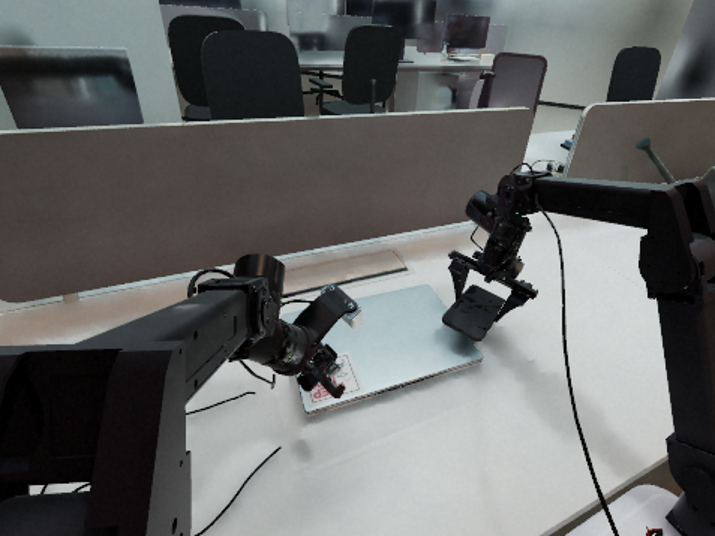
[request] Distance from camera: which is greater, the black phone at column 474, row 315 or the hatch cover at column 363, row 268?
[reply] hatch cover
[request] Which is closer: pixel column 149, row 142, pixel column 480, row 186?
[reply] pixel column 149, row 142
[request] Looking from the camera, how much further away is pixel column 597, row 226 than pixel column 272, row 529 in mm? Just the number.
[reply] 636
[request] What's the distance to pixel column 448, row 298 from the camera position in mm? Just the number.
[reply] 895
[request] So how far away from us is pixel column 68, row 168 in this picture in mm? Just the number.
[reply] 730
